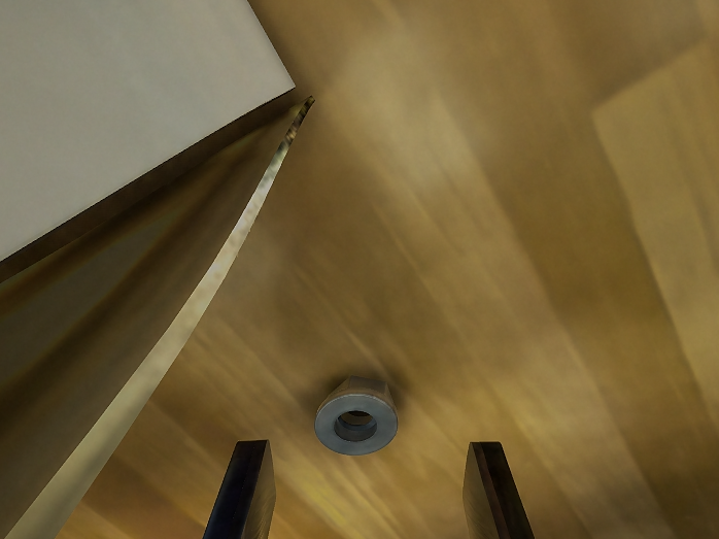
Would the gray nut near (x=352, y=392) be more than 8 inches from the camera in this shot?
No
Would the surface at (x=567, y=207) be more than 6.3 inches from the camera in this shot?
No
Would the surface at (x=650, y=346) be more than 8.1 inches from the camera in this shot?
No
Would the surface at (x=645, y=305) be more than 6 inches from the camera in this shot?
No
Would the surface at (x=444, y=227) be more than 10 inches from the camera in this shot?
No
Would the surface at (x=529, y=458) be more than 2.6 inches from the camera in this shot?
Yes
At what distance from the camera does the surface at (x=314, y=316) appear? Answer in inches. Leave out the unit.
5.0
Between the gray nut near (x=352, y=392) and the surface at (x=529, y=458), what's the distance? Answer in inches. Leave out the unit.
2.8
